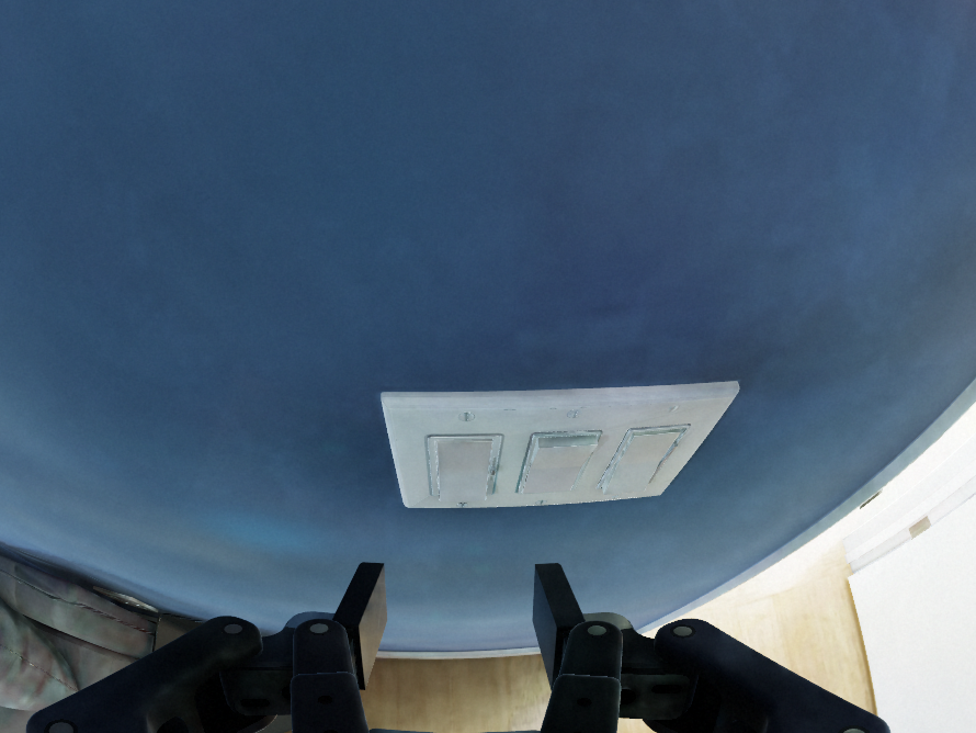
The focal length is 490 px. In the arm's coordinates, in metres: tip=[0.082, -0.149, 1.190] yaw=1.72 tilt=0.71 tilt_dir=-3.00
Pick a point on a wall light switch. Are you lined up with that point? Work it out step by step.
Wall light switch: at (435, 415)
Going straight down, the gripper lands at: (461, 683)
Gap right in the image: about -0.011 m
Gap up in the image: about 0.076 m
Image right, in the arm's axes = (cos(yaw), sin(yaw)) = (cos(1.72), sin(1.72)) = (-0.149, 0.989)
Image up, in the arm's axes = (-sin(yaw), cos(yaw)) = (-0.989, -0.149)
Move = gap right * image right + gap up * image up = -0.011 * (-0.149, 0.989) + 0.076 * (-0.989, -0.149) = (-0.074, -0.022) m
Goal = tip + move = (0.082, -0.149) + (-0.074, -0.022) = (0.008, -0.171) m
Distance to move = sqrt((-0.074)^2 + (-0.022)^2) = 0.077 m
Lined up (within 0.02 m)? 0.077 >= 0.02, so no
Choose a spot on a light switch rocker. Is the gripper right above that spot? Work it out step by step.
Light switch rocker: at (469, 469)
Going straight down, the gripper lands at: (461, 683)
Gap right in the image: about 0.004 m
Gap up in the image: about 0.075 m
Image right, in the arm's axes = (cos(yaw), sin(yaw)) = (cos(1.72), sin(1.72)) = (-0.149, 0.989)
Image up, in the arm's axes = (-sin(yaw), cos(yaw)) = (-0.989, -0.149)
Move = gap right * image right + gap up * image up = 0.004 * (-0.149, 0.989) + 0.075 * (-0.989, -0.149) = (-0.075, -0.007) m
Goal = tip + move = (0.082, -0.149) + (-0.075, -0.007) = (0.007, -0.156) m
Distance to move = sqrt((-0.075)^2 + (-0.007)^2) = 0.075 m
Lined up (within 0.02 m)? 0.075 >= 0.02, so no
